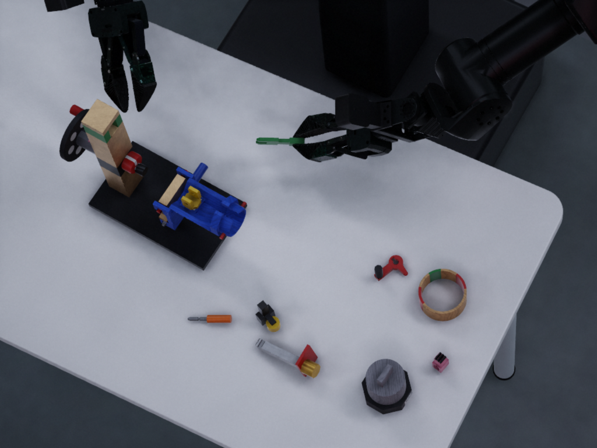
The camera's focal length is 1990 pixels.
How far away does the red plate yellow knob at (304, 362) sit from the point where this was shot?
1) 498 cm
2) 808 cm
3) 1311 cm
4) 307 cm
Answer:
4
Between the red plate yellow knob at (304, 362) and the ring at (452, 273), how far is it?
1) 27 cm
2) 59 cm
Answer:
1
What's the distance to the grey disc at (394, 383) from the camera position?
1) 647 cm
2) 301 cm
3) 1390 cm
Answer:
2
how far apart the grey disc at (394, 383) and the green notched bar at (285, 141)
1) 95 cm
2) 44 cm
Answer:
2
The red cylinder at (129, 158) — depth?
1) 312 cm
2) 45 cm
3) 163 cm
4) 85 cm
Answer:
1
